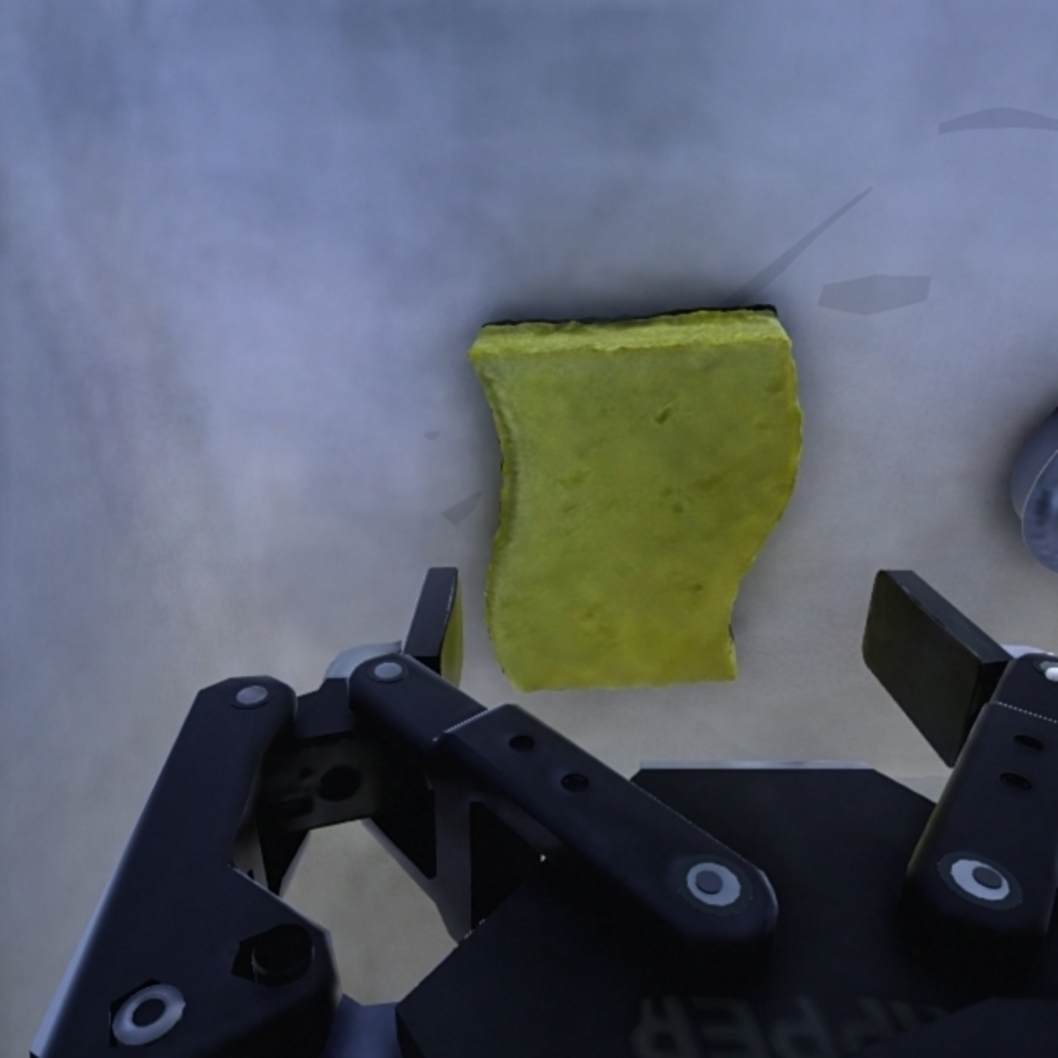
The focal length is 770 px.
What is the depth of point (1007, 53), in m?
0.15
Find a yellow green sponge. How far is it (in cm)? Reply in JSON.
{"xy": [705, 407], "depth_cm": 17.4}
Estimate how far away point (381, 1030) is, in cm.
7.2
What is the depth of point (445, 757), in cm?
9.4
